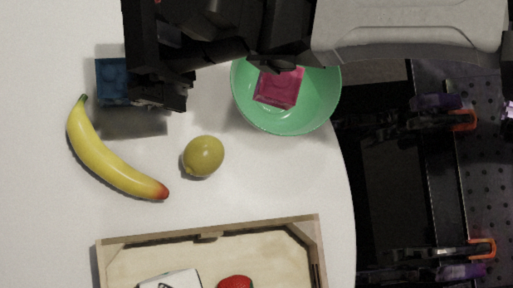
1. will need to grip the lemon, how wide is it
56 millimetres
